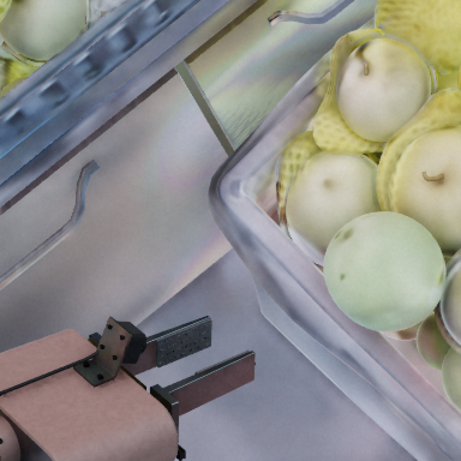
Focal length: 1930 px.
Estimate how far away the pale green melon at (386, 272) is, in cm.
156.6
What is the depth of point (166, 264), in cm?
218.2
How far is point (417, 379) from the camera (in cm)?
159.5
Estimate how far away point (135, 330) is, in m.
1.370
